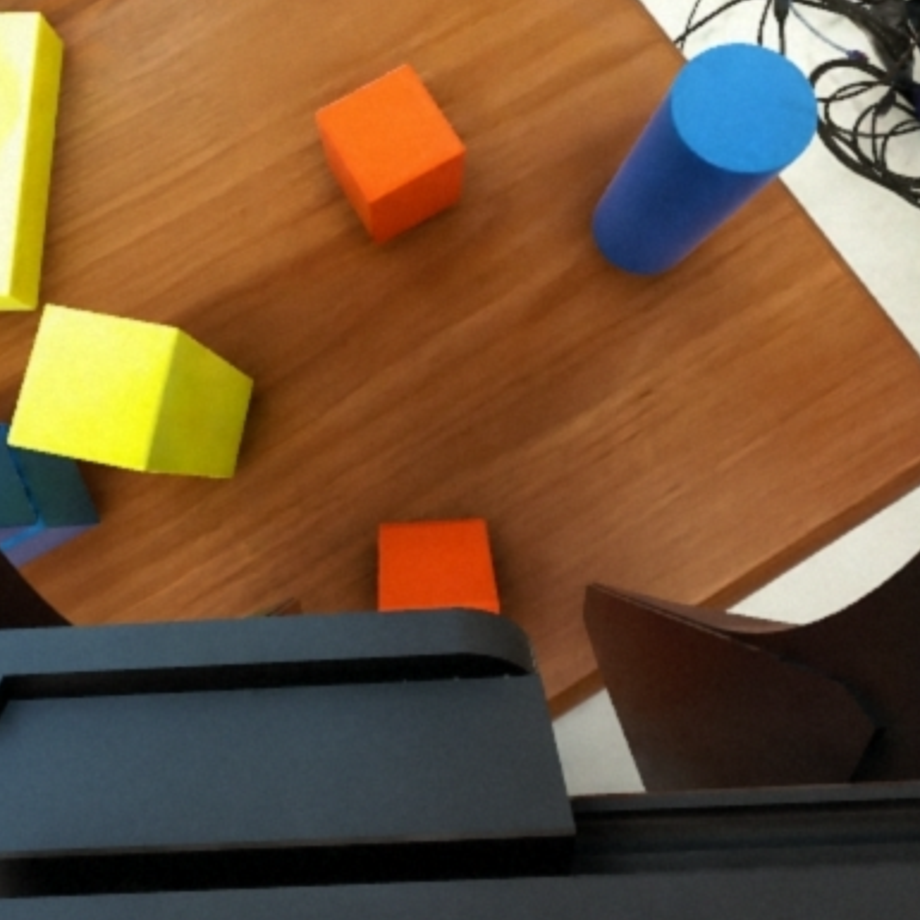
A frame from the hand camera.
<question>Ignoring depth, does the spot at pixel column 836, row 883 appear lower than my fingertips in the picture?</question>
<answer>yes</answer>
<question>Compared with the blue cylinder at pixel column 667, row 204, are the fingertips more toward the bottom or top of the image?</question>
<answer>bottom</answer>
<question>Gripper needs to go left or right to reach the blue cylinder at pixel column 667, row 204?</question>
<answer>right</answer>
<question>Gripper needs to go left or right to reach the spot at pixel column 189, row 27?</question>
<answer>left</answer>
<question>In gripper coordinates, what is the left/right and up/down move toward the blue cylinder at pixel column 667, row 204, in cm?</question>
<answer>5.2 centimeters right; 8.3 centimeters up</answer>
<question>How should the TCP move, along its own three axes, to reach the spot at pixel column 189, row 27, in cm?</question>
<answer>7.7 centimeters left; 11.6 centimeters up; 13.4 centimeters forward</answer>
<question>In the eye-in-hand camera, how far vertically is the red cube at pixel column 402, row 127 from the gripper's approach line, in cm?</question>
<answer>9.5 centimeters up</answer>
